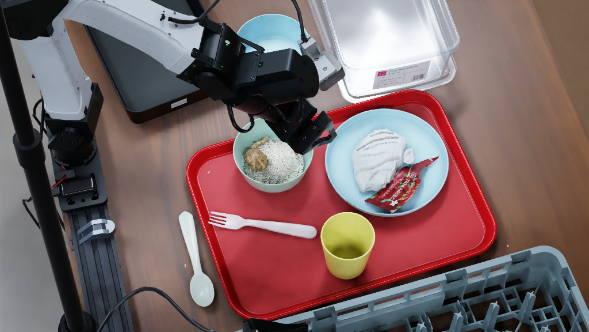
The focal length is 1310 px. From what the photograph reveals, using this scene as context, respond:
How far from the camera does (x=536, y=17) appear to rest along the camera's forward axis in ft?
6.978

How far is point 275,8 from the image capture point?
2.138 meters

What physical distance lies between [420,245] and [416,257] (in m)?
0.021

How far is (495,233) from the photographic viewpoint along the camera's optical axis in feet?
6.250

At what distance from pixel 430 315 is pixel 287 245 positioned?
231mm

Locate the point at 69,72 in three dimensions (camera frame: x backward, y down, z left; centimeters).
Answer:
(-175.3, -12.5, 30.1)

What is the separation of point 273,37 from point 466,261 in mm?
489

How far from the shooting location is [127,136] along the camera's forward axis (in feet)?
6.612

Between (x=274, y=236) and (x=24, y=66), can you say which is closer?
(x=274, y=236)

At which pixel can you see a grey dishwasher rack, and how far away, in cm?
(554, 277), 182.3 cm

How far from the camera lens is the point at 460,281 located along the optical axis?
1.799 m

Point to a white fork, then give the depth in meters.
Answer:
(312, 232), 1.918 meters

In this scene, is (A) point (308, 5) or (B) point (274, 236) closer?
(B) point (274, 236)

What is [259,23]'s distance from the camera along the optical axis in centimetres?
207.9

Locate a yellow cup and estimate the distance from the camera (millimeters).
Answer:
(353, 231), 1877 millimeters

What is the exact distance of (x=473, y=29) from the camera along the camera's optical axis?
2115 mm

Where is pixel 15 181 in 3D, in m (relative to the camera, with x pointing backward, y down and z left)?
(-2.857, 0.035, 0.608)

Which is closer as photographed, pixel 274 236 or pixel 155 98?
pixel 274 236

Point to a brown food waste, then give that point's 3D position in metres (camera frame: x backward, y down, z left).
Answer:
[252, 158], at (-1.948, -0.012, 0.063)

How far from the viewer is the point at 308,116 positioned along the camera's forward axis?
1.790 meters

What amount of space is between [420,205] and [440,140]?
0.358ft

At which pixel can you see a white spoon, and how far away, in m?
(205,288), 1.881 m

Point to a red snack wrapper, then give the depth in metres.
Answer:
(390,195), 1.942 metres
